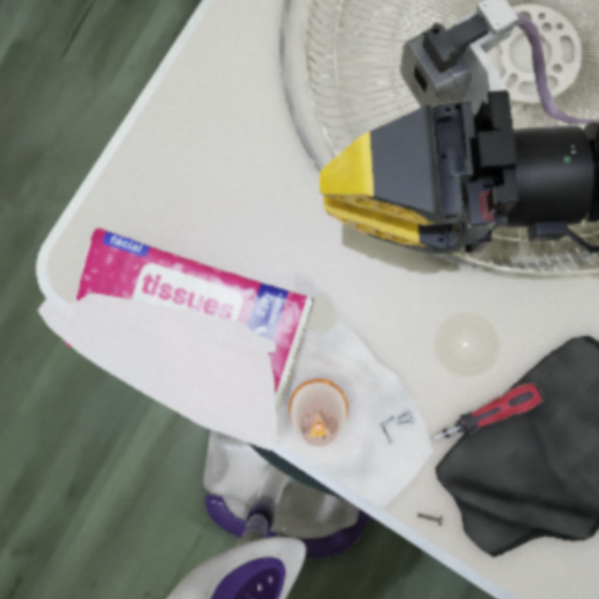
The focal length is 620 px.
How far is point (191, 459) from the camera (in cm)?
111.8
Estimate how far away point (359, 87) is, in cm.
61.2
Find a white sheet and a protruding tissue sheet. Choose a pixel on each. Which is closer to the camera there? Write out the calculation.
White sheet: at (387, 469), depth ≈ 57.5 cm
Protruding tissue sheet: at (199, 359), depth ≈ 49.5 cm
Depths: 49.5 < 57.5
Closer: protruding tissue sheet
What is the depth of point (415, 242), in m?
0.381
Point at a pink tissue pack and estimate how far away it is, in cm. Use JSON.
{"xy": [113, 271], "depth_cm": 52.6}
